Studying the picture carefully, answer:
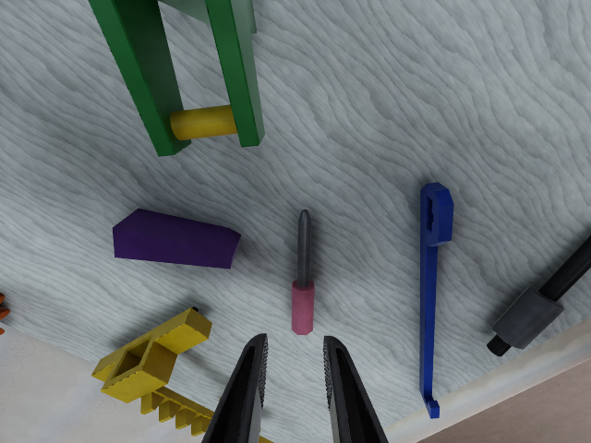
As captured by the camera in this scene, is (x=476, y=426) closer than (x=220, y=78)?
No

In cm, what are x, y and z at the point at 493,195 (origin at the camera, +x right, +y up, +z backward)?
(9.8, 1.3, -13.4)

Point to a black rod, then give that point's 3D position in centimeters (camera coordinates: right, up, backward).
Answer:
[523, 325], at (12.8, -5.8, -15.1)

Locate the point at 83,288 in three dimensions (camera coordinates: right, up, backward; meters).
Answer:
(-0.131, -0.041, -0.167)

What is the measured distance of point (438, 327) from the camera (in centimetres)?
17.5

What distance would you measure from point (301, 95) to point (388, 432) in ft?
0.939

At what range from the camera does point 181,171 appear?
131 mm

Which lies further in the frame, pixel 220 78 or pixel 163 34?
pixel 220 78

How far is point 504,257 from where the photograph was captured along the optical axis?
15.0cm

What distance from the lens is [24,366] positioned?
0.210 m

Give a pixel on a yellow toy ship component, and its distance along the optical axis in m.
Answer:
(136, 377), 0.143 m

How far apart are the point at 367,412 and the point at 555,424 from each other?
1371 mm

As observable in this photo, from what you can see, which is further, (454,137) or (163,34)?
(454,137)

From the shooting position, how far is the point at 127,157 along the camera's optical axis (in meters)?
0.129

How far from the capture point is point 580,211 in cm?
13.7

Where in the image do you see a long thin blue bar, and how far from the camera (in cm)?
(442,210), 11.5 cm

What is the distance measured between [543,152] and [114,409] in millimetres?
352

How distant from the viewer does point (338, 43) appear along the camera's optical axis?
0.350ft

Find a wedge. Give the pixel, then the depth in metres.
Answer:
(194,243), 0.126 metres

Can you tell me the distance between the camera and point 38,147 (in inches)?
5.03

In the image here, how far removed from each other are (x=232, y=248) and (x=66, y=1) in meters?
0.116
